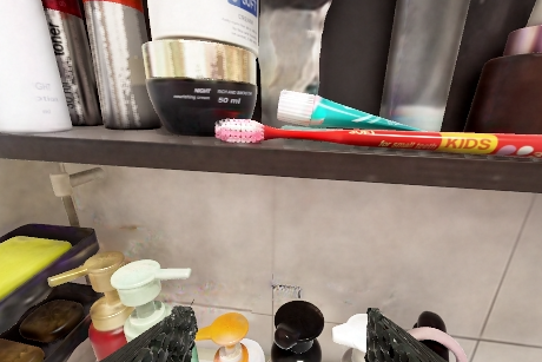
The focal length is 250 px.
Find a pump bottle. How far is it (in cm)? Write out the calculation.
Pixel: (291, 359)
Opposite edges: (270, 354), (321, 354)
Span in pixels = 321 - 270 = 51 px
Physical span ≈ 4.4 cm
Depth = focal length × physical span / span in pixels = 250 × 4.4 / 51 = 21.6 cm
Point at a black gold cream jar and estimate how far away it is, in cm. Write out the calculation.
Pixel: (193, 100)
Opposite edges: (154, 107), (254, 107)
Span in pixels = 254 - 154 = 100 px
Physical span ≈ 6.4 cm
Depth = focal length × physical span / span in pixels = 250 × 6.4 / 100 = 16.0 cm
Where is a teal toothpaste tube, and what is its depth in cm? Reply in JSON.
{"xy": [331, 110], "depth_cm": 15.0}
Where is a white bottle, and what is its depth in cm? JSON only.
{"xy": [6, 41], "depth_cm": 13.7}
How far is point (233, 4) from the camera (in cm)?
14.4
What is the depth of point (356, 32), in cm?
19.7
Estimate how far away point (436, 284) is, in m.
0.282
